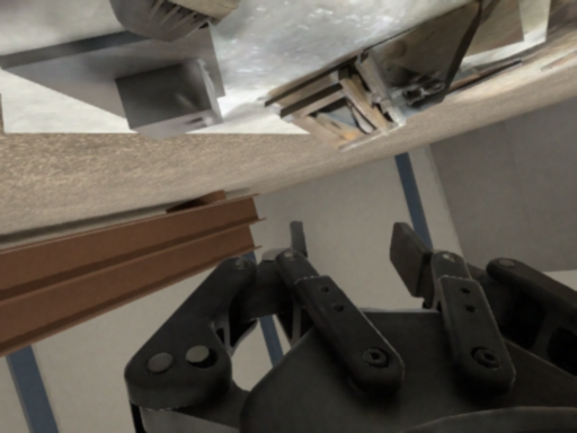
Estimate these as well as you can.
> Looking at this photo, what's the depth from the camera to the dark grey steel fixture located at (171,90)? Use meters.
0.424 meters
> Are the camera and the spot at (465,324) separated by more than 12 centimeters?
no
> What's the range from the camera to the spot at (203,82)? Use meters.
0.428 meters
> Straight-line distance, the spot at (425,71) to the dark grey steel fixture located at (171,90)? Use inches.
19.3 inches
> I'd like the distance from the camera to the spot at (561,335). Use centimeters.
10.4 centimeters
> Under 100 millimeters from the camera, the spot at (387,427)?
yes
